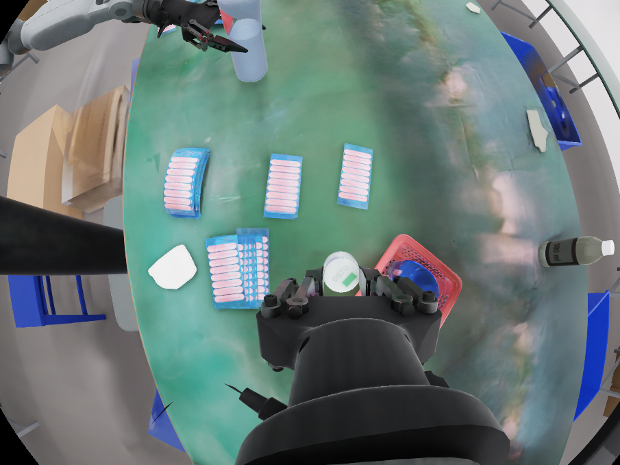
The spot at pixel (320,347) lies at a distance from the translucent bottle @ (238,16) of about 15.5 in.
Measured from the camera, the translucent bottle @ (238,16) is 10.1 in away.
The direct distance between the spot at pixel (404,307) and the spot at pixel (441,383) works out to 2.1 in.
